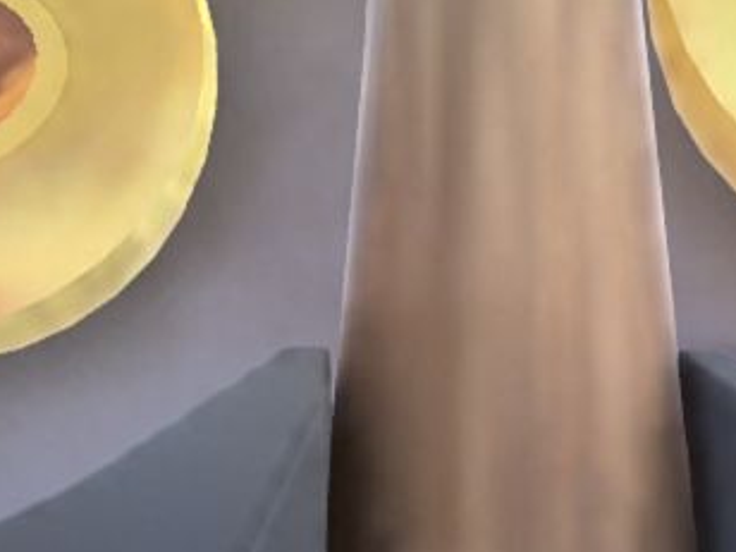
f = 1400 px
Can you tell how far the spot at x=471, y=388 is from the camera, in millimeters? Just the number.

69

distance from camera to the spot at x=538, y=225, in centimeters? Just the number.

7.2

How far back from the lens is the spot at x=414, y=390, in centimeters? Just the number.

7.0

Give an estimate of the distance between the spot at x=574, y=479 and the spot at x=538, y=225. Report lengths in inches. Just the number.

0.5

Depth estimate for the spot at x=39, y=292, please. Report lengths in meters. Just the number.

0.143

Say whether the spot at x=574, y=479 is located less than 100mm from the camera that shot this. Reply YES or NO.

YES

